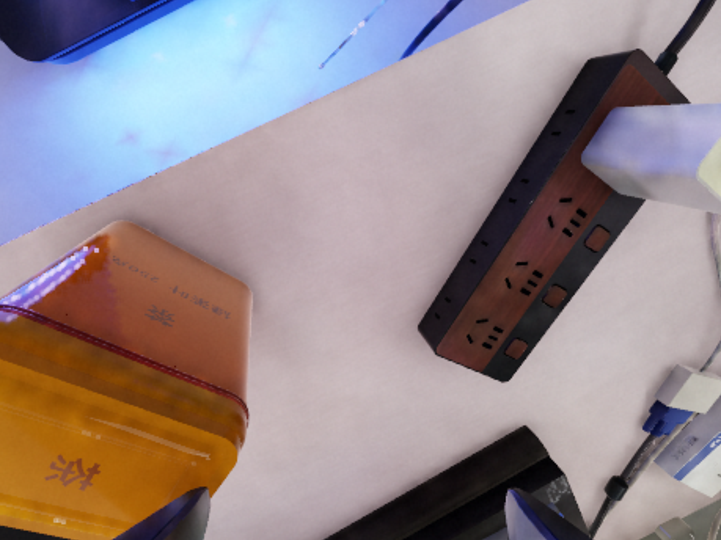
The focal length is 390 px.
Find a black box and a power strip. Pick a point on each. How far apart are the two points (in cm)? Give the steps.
Black box: at (514, 446), depth ≈ 33.1 cm
Power strip: at (563, 229), depth ≈ 24.0 cm
Offset in the image plane ≈ 16.3 cm
Depth offset = 33.1 - 24.0 = 9.1 cm
Total distance = sqrt(offset in the image plane^2 + depth offset^2) = sqrt(16.3^2 + 9.1^2) = 18.7 cm
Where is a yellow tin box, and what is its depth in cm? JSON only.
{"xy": [146, 305], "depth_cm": 15.0}
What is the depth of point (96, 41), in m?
0.659
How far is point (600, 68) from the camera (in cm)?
21.1
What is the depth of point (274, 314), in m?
0.249
